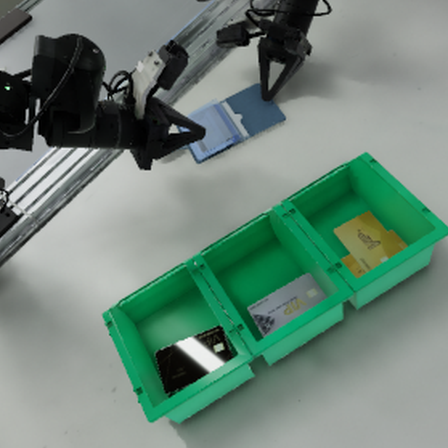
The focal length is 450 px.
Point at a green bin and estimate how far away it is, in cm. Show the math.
Pixel: (138, 334)
Edges: (139, 289), (210, 404)
Span in the image = √((210 − 139)² + (404 − 289)²) = 135 px
Real span ≈ 16.4 cm
Depth = focal length × real span ÷ span in the image = 450 × 16.4 ÷ 135 = 54.7 cm
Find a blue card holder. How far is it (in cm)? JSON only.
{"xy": [232, 126], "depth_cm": 69.4}
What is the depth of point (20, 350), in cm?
60.7
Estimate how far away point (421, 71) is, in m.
0.678
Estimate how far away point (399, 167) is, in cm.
60.5
